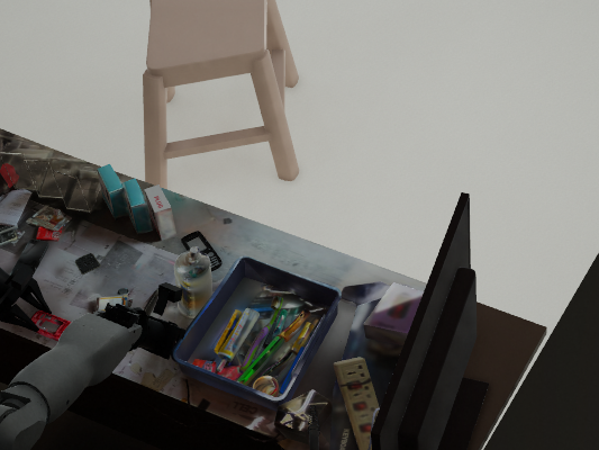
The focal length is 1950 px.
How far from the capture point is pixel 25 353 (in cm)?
468.0

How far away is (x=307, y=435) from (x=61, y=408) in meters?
0.501

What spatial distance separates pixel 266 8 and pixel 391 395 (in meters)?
2.010

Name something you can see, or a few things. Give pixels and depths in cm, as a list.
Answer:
- blue tray (236,289): 395.7 cm
- stool (180,59): 493.2 cm
- television (448,306): 358.3 cm
- foil sachet (52,222): 411.8 cm

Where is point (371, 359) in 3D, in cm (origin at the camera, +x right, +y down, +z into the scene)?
(14.0, 26.1, 379.1)

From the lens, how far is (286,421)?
12.132 feet

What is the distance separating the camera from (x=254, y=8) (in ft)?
16.516

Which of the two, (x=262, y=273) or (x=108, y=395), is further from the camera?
(x=108, y=395)

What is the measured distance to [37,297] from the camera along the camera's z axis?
3934mm

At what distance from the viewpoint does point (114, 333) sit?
3.594m

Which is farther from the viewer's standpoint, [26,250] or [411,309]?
[26,250]

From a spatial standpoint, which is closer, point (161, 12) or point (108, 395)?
point (108, 395)

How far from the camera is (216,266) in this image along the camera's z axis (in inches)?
158.08

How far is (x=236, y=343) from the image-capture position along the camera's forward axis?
151.01 inches

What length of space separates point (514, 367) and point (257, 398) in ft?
1.648

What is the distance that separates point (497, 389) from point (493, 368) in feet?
0.169

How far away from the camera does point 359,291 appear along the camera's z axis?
3916 millimetres

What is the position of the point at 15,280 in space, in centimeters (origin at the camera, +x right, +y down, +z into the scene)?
(-55.8, 10.9, 383.3)
